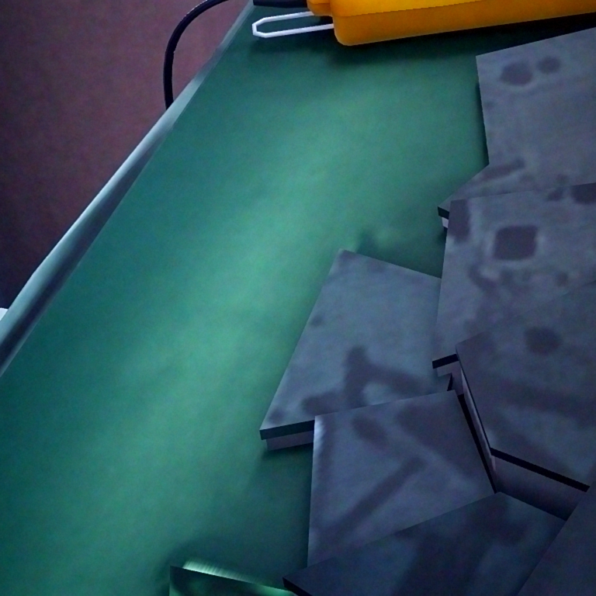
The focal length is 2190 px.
- The black cord at (x=178, y=28): less than 400 millimetres from camera?
[1] No
[2] Yes
- [1] No
- what is distance of the surface at (x=317, y=304) to the camera
[1] 113 millimetres
[2] 543 millimetres
[3] 190 millimetres
[4] 321 millimetres
- [2] 543 millimetres
- Along the viewing direction, how far away is the surface at (x=123, y=89)?
[1] 2010 millimetres
[2] 935 millimetres
[3] 4323 millimetres
- [2] 935 millimetres
- Compute the norm of the vector from the surface at (x=593, y=590) to the surface at (x=317, y=304).
[1] 122 millimetres
[2] 200 millimetres
- [1] 122 millimetres
